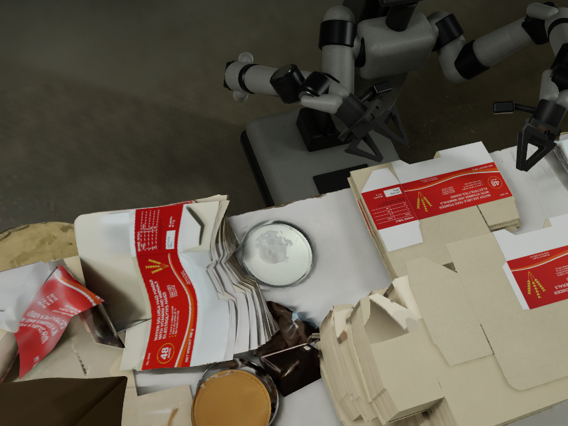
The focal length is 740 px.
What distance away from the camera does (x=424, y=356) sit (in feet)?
3.83

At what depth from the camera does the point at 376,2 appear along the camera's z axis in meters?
1.88

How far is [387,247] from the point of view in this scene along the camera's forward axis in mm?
1484

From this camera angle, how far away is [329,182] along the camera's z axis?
7.924 feet

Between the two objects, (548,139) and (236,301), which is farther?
(548,139)

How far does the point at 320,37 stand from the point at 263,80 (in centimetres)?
38.6

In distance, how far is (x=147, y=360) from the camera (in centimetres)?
129.0

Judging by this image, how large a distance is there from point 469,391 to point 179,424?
1.642ft

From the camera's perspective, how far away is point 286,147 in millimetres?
2463

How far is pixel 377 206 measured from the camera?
153.1 cm

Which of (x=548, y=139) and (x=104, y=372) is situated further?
(x=548, y=139)

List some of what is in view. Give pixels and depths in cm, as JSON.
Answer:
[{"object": "opened carton", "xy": [13, 307], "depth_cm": 133.3}, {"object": "round shallow container", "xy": [276, 253], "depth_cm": 148.0}]

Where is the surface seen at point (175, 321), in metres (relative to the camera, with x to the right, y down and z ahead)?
(-0.195, 0.194, 1.328)

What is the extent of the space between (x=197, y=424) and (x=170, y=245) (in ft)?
1.10

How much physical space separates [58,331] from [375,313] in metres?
0.55

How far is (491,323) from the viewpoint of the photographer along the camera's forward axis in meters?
1.21

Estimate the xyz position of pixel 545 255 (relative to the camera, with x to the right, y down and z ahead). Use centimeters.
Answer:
(45.7, 7.5, 128.9)

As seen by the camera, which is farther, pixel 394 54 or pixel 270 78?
pixel 394 54
